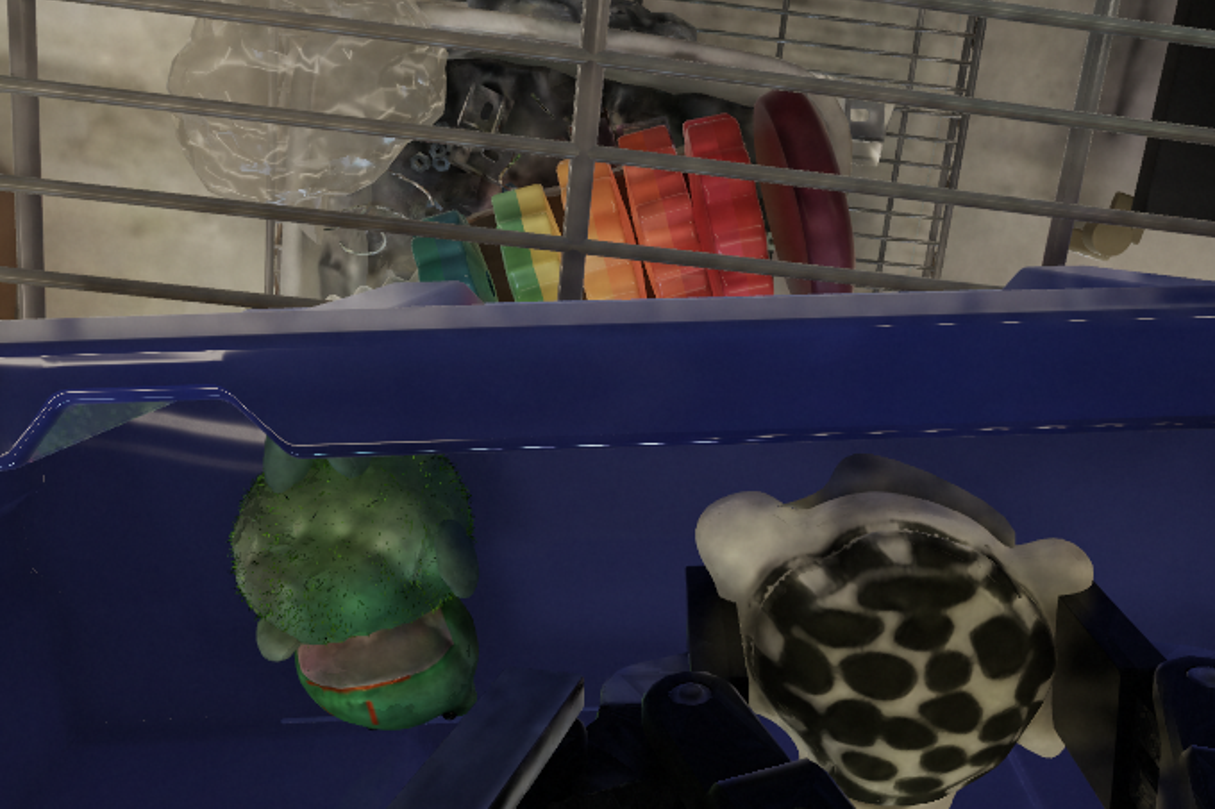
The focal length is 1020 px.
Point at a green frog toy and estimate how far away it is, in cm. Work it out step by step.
Location: (397, 613)
Endpoints: (238, 583), (477, 583)
Size in the image = 477 − 238 = 239 px
Actual size ≈ 4.6 cm
Distance = focal length × actual size ÷ size in the image = 1020 × 4.6 ÷ 239 = 19.6 cm
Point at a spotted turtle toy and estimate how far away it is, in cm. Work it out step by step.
Location: (919, 631)
Endpoints: (861, 453), (969, 783)
Size in the image = √((969 − 861)² + (783 − 453)²) = 347 px
Actual size ≈ 5.1 cm
Distance = focal length × actual size ÷ size in the image = 1020 × 5.1 ÷ 347 = 15.0 cm
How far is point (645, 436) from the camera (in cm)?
9.3
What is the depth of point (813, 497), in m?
0.156
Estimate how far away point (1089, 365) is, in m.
0.093
